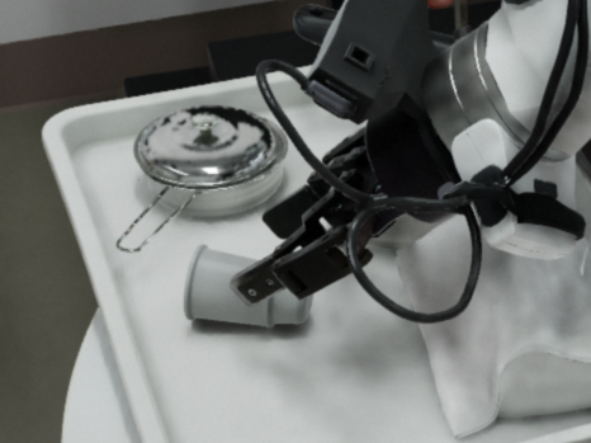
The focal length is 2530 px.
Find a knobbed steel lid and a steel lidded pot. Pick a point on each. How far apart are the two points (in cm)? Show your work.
Knobbed steel lid: pixel (192, 132), depth ≈ 163.7 cm
Steel lidded pot: pixel (216, 202), depth ≈ 161.5 cm
Gap across the image ≈ 4.9 cm
Depth gap = 163.7 - 161.5 = 2.2 cm
Distance = sqrt(gap across the image^2 + depth gap^2) = sqrt(4.9^2 + 2.2^2) = 5.4 cm
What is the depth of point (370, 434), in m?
1.43
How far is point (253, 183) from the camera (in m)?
1.62
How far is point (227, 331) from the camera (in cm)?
152.0
